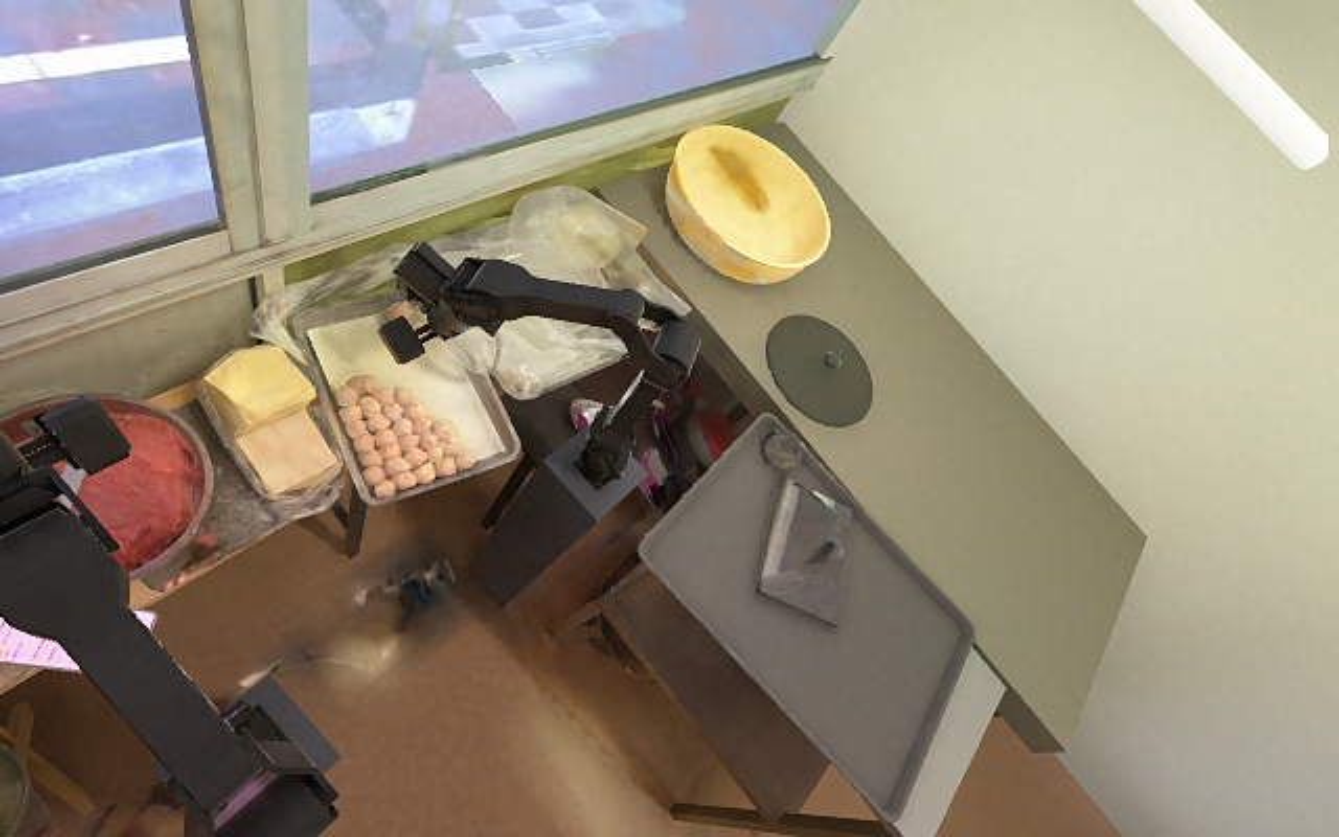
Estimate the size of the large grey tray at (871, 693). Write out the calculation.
Actual size ≈ 60.2 cm
Edge pixels: (698, 480), (936, 729)
Size in the image = sqrt((936 - 698)^2 + (729 - 480)^2) = 344 px
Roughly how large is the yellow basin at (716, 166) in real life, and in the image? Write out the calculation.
Actual size ≈ 39.1 cm
Edge pixels: (680, 142), (805, 267)
Size in the image = sqrt((805 - 680)^2 + (267 - 142)^2) = 177 px
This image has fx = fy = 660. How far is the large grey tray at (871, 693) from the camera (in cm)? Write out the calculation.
Distance from the camera = focal length * actual size / size in the image = 660 * 60.2 / 344 = 115.5 cm
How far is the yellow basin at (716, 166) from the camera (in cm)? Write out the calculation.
Distance from the camera = focal length * actual size / size in the image = 660 * 39.1 / 177 = 145.8 cm
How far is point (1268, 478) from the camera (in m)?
1.474
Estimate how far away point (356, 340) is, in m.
1.063
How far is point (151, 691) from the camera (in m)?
0.438
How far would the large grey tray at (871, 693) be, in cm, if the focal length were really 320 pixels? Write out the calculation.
Distance from the camera = focal length * actual size / size in the image = 320 * 60.2 / 344 = 56.0 cm
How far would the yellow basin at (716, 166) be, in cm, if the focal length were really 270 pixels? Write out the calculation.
Distance from the camera = focal length * actual size / size in the image = 270 * 39.1 / 177 = 59.6 cm
